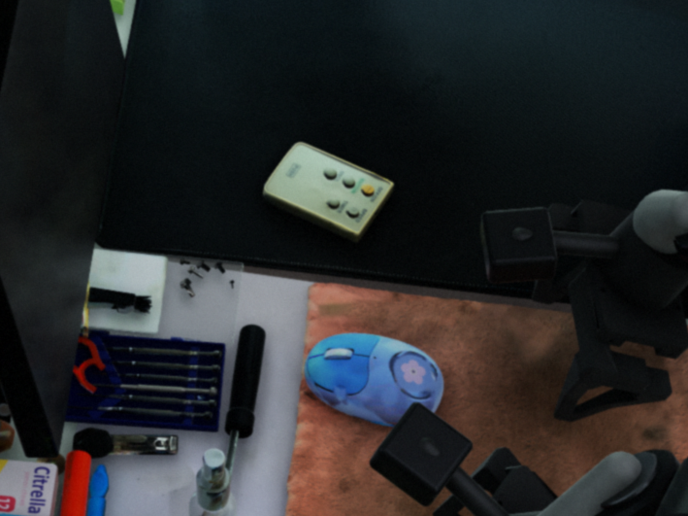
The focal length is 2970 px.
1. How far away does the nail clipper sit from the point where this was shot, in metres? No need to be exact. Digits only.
1.9
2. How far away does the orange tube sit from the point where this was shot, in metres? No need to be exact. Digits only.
1.9
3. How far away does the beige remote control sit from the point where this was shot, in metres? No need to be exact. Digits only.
2.1
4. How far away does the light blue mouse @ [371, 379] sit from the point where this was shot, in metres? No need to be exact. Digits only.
1.9
